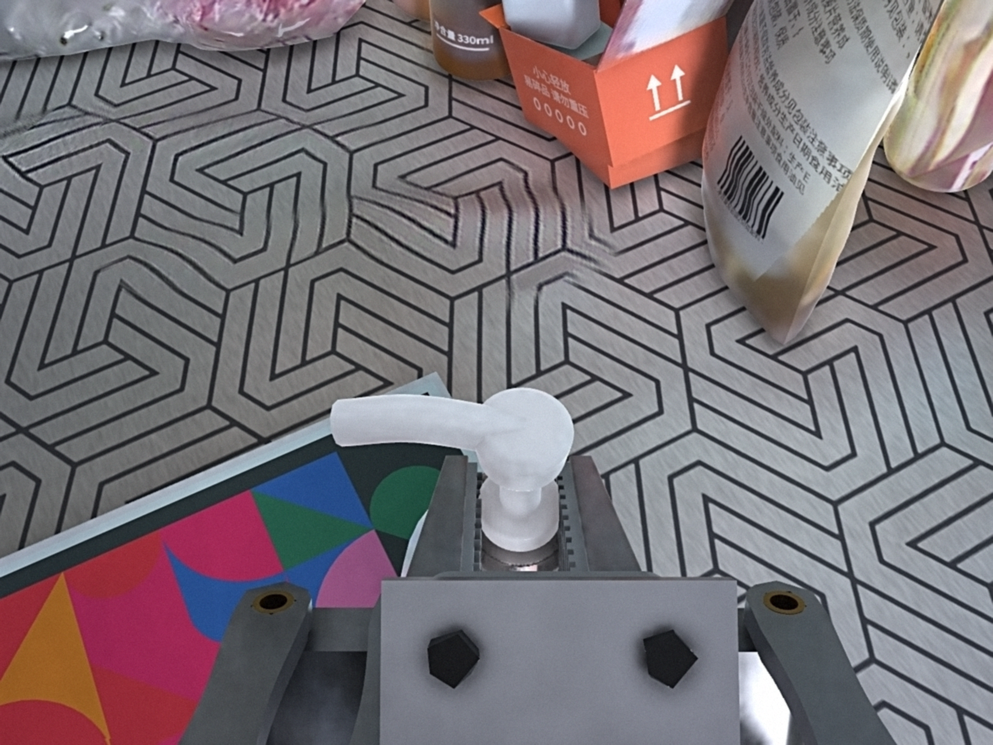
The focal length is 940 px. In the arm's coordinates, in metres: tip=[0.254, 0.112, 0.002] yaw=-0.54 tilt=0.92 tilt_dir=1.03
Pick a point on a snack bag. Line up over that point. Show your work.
Snack bag: pixel (767, 108)
Going straight down, the gripper lands at: (517, 537)
Gap right in the picture ~ 0.099 m
Gap up in the picture ~ 0.199 m
Picture right, in the arm's axes = (cos(yaw), sin(yaw)) = (cos(-0.54), sin(-0.54)) = (0.858, -0.514)
Picture up, in the arm's axes = (-sin(yaw), cos(yaw)) = (0.514, 0.858)
Move = gap right * picture right + gap up * picture up = 0.099 * (0.858, -0.514) + 0.199 * (0.514, 0.858) = (0.187, 0.120) m
Target = tip + move = (0.254, 0.112) + (0.187, 0.120) = (0.441, 0.232) m
Length of the move = sqrt(0.187**2 + 0.120**2) = 0.222 m
Lined up already (within 0.02 m)? 0.222 >= 0.02, so no
